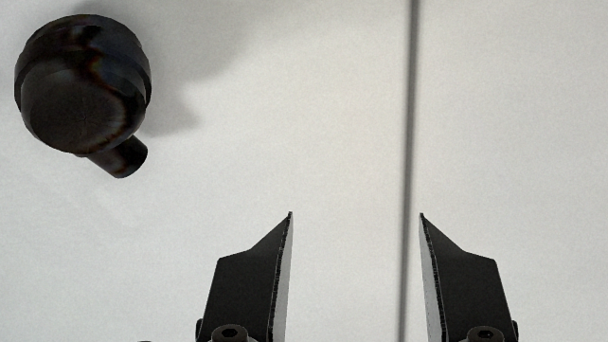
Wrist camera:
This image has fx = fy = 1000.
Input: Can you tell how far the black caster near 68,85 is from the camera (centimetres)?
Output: 29.4cm
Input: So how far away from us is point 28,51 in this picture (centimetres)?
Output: 30.2cm
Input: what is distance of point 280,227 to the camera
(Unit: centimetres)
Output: 20.4cm
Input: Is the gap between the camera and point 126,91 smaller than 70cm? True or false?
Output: true
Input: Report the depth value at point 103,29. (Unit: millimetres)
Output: 302mm
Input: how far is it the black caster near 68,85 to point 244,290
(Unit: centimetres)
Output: 14.1cm
